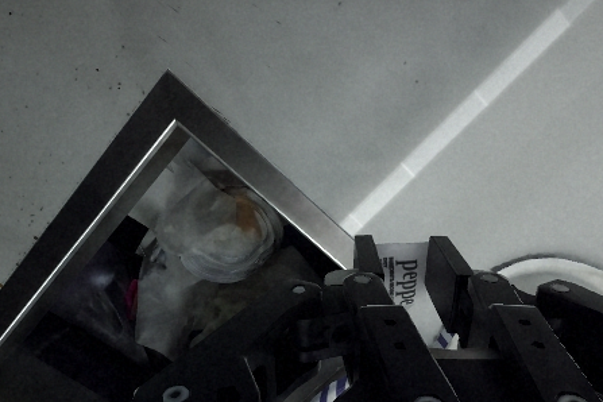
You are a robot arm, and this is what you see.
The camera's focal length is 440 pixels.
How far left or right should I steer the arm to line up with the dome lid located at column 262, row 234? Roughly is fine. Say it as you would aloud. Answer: left: nine centimetres
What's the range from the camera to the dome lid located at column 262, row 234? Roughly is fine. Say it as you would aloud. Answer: forty-three centimetres
